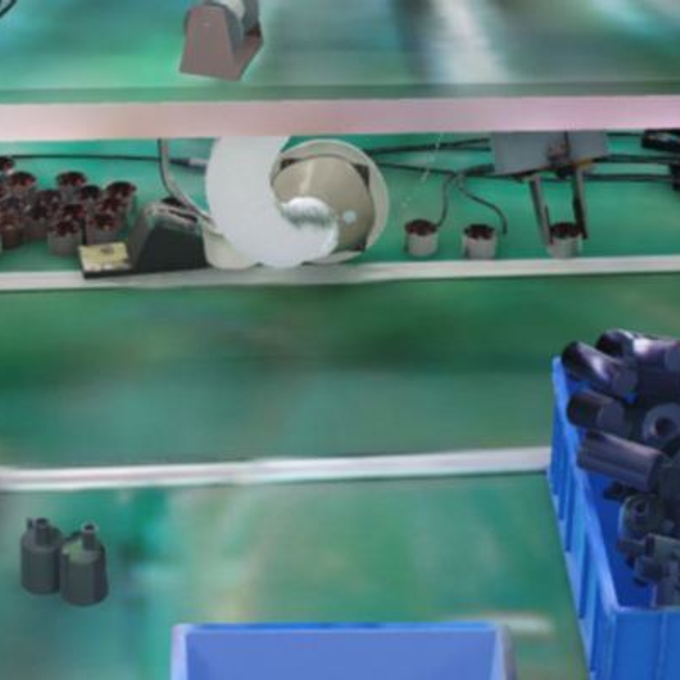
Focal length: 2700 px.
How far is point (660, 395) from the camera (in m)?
3.142
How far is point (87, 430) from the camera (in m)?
3.322
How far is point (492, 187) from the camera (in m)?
3.850
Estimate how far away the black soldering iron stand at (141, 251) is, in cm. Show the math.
Real span ≈ 8.4 cm
Edges: (138, 214), (143, 273)
Span in pixels = √((143 - 138)² + (273 - 214)²) = 59 px
Distance = focal length × real span / span in pixels = 2700 × 8.4 / 59 = 384.4 cm
